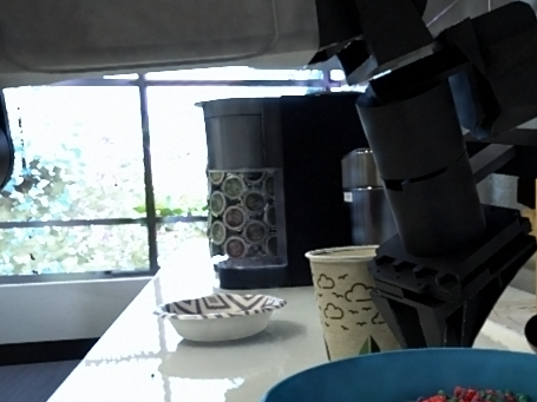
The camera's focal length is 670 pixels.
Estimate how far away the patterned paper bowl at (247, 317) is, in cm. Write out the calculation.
Real size: about 12.4 cm
Opposite edges: (156, 317), (269, 317)
Apparent size = 269 - 156 = 113 px
Depth = focal length * real size / apparent size = 670 * 12.4 / 113 = 73.5 cm
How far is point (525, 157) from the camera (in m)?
0.458
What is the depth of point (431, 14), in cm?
142.7
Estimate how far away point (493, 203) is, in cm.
115.9
